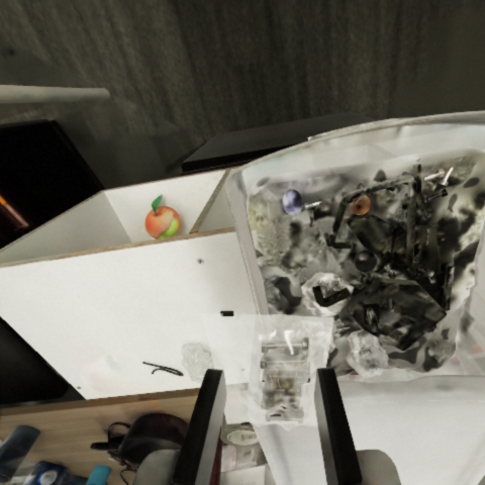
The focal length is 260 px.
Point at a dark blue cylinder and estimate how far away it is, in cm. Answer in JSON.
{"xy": [8, 450], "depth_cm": 62.3}
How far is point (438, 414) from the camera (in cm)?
16.4
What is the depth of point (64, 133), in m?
0.97
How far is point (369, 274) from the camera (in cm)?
16.3
